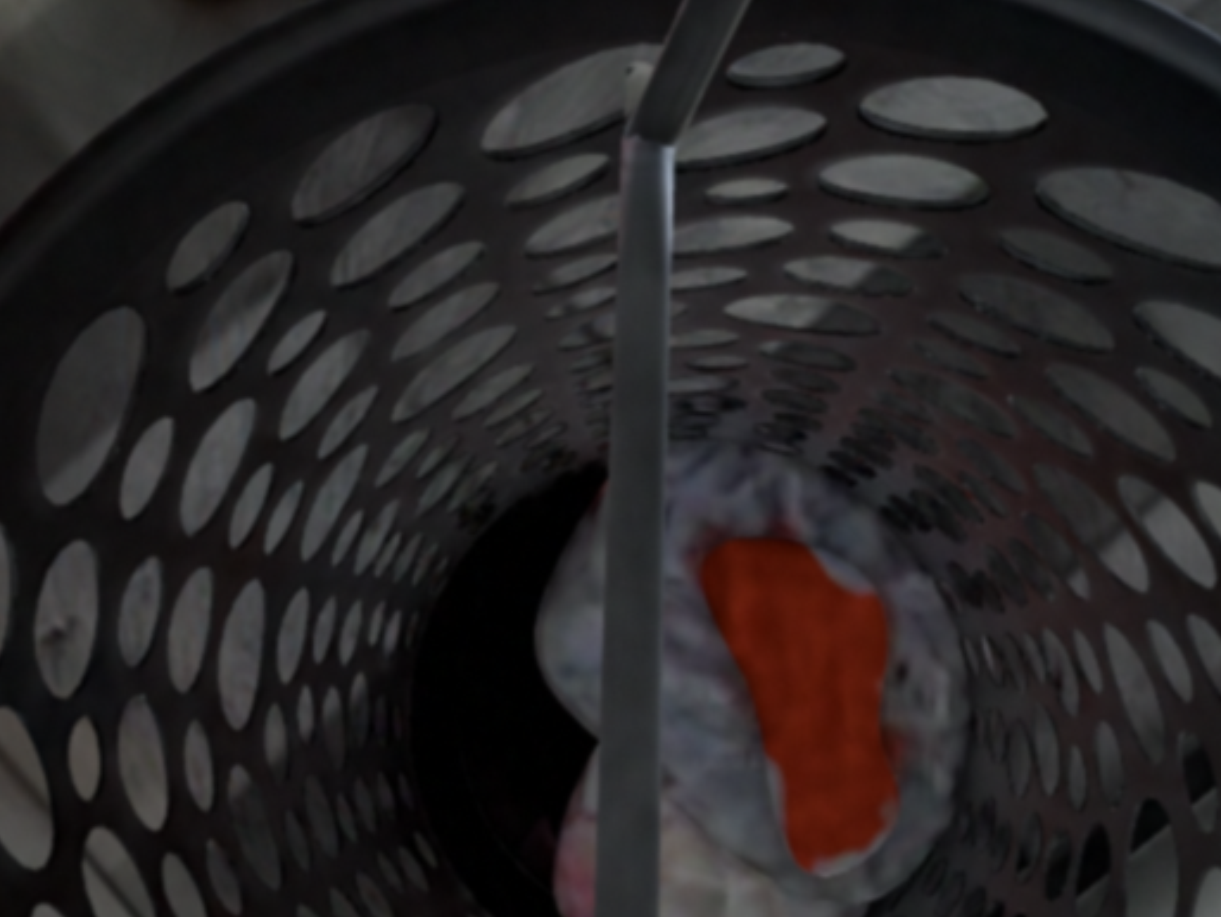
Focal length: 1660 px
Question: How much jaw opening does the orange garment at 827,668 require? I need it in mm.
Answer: Approximately 68 mm.

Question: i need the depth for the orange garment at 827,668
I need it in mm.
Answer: Approximately 817 mm.

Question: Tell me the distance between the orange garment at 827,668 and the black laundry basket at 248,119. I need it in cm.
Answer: Approximately 49.9 cm.

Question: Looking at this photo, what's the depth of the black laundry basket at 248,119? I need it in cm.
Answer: Approximately 37.3 cm.

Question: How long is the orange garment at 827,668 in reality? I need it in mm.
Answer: Approximately 164 mm.

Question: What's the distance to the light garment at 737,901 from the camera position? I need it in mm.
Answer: Approximately 871 mm.

